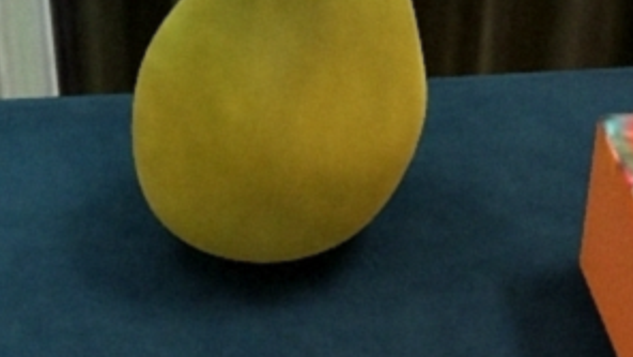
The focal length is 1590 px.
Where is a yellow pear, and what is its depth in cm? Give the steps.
Pixel: (317, 86)
Opposite edges: (132, 121), (422, 121)
Span in pixels = 422 - 132 = 290 px
True span ≈ 7.0 cm
Distance = focal length × true span / span in pixels = 1590 × 7.0 / 290 = 38.4 cm
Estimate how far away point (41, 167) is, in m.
0.432
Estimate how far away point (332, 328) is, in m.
0.384
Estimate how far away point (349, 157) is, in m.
0.372
